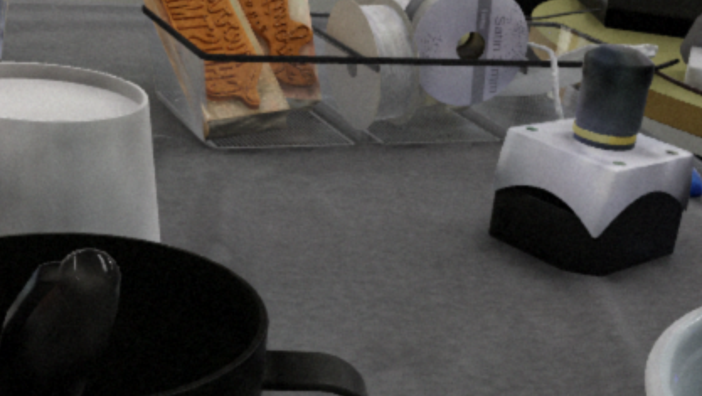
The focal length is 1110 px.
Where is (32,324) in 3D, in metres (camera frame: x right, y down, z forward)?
(-0.050, 0.021, 0.187)

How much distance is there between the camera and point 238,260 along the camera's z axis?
523mm

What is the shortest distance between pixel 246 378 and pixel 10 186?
0.389 feet

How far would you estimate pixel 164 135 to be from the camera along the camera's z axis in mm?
690

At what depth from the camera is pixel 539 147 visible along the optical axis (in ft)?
1.846

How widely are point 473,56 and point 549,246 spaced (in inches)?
8.28

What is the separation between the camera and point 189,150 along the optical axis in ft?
2.207

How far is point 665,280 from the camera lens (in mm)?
564

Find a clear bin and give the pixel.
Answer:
(409, 96)

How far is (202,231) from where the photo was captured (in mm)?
550

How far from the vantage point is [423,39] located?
714 millimetres

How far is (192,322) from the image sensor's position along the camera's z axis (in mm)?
277

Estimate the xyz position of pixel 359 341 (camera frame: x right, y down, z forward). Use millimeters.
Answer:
(4, 60, 467)
